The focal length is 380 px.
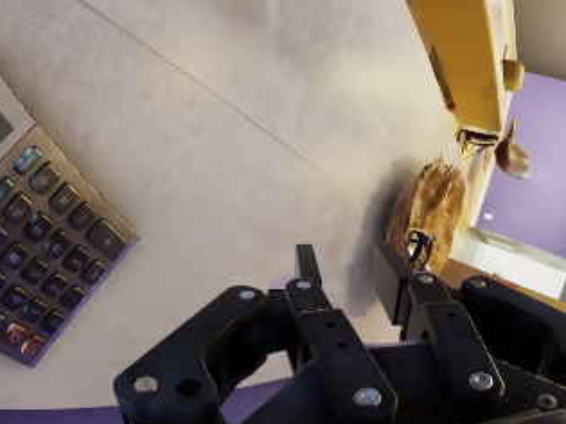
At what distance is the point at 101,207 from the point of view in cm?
17.0

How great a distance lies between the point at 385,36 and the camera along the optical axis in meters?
0.347

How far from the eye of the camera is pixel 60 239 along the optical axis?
0.508 ft

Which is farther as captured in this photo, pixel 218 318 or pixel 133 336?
pixel 133 336

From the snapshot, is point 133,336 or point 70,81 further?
point 133,336

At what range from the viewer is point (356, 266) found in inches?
18.39

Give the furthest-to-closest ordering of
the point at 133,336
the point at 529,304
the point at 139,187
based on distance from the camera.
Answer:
the point at 133,336 > the point at 139,187 > the point at 529,304

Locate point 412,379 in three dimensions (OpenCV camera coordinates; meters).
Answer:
(0.030, 0.040, 0.080)

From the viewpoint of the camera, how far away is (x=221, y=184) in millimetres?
244

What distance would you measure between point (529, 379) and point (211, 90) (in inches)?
8.10

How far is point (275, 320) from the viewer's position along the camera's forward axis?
0.115 meters

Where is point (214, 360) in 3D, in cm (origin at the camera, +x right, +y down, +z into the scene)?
(-1.8, 3.9, 9.4)

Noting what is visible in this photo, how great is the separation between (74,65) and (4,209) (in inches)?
2.80

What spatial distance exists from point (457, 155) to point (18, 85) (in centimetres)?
75.9

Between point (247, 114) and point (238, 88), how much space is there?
0.063 ft

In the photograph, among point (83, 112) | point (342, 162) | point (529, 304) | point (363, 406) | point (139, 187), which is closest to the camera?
point (363, 406)

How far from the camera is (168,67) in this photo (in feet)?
0.603

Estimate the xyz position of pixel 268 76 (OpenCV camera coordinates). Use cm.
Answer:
(-1.0, -9.1, 24.3)

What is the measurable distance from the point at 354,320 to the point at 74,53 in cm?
49.6

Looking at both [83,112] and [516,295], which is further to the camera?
[83,112]

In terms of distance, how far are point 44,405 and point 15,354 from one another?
0.056m

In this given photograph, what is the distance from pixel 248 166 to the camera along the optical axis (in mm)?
258

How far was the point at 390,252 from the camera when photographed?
154 mm
